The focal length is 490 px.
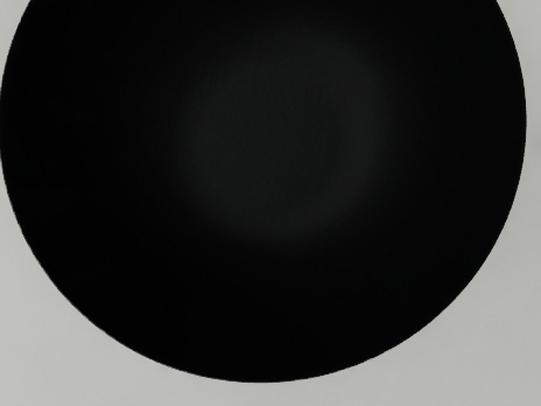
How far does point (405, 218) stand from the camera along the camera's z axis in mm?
204

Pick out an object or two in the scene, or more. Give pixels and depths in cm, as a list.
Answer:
- black bowl (344, 200): 22.0 cm

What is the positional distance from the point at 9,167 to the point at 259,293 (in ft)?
0.338

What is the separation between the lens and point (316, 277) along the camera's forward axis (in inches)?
8.13

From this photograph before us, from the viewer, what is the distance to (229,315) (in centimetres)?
18.7

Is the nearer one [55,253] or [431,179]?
[55,253]

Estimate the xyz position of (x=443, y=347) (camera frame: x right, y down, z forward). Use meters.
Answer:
(0.085, 0.071, 0.234)

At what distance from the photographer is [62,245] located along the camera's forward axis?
6.24 inches

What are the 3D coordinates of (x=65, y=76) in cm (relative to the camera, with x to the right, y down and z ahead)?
(-7.1, -4.4, 17.1)

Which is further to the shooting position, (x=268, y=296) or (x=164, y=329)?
(x=268, y=296)

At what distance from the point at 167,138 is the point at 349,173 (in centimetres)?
8.2

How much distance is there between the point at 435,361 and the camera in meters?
0.234

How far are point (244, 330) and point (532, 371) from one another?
6.19 inches

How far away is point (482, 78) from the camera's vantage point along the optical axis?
18.0 cm

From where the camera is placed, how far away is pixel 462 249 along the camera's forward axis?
17.4 centimetres

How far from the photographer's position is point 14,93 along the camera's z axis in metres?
0.149

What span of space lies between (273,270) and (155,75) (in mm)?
96

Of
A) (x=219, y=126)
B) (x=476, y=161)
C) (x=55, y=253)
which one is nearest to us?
(x=55, y=253)
